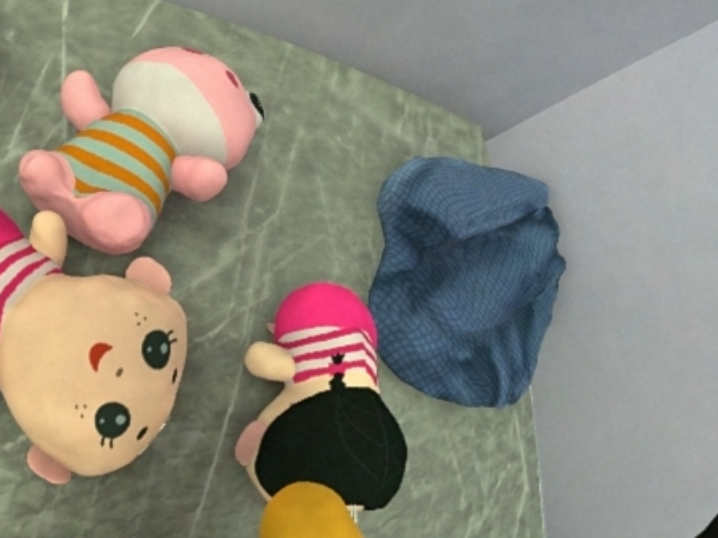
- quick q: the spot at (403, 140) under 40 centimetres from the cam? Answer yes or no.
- no
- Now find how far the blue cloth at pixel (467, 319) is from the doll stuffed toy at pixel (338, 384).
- around 20.3 centimetres
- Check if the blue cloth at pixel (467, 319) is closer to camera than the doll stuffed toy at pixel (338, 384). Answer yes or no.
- no
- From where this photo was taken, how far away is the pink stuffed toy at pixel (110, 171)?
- around 29.7 centimetres
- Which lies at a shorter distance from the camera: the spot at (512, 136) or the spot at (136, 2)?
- the spot at (136, 2)
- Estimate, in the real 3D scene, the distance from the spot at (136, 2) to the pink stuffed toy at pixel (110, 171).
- around 23.0 centimetres
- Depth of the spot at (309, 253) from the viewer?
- around 46.8 centimetres
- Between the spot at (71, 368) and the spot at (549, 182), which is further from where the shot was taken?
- the spot at (549, 182)
